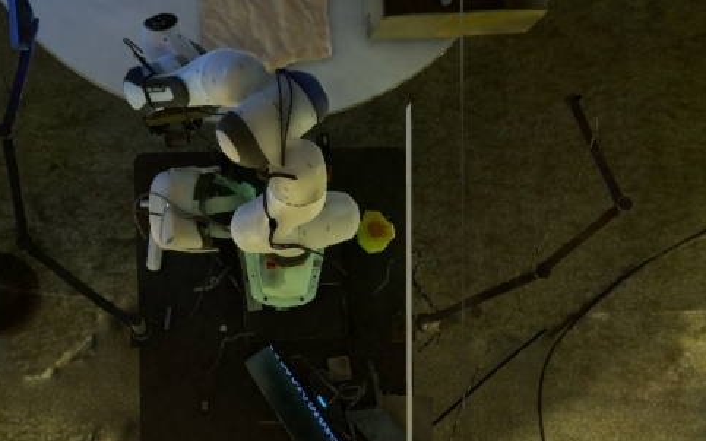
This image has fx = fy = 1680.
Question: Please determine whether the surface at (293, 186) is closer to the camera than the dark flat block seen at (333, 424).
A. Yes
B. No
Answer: A

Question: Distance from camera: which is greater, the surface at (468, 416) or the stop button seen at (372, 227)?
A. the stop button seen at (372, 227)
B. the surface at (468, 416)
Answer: B

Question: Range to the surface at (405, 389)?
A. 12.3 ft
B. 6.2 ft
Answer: A

